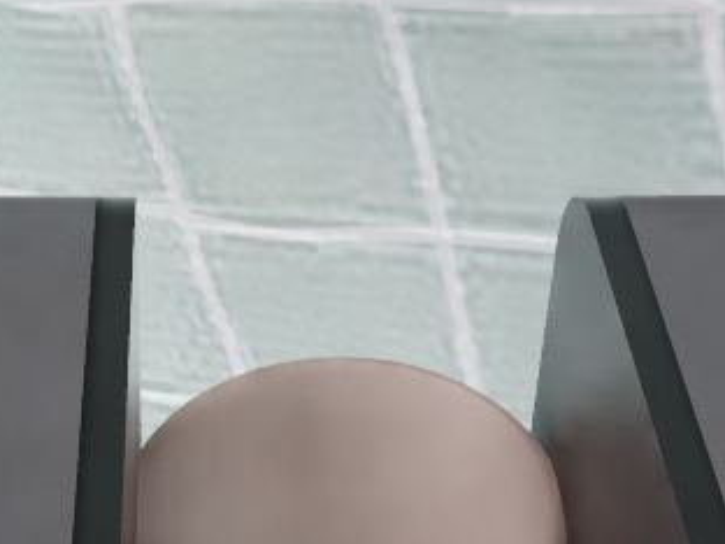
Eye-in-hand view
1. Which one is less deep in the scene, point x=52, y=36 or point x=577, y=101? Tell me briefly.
Point x=577, y=101 is nearer the lens.
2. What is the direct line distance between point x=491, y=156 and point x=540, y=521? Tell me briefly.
8.3 in or so.
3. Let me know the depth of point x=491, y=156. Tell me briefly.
Depth: 11.8 in.
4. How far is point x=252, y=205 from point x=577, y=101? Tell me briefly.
Approximately 2.5 in.
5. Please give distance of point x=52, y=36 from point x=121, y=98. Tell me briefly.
Roughly 0.6 in in a straight line.
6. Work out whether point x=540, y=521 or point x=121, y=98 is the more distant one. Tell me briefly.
Point x=121, y=98, it's more distant.
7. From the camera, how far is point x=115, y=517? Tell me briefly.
Depth: 2.7 in.
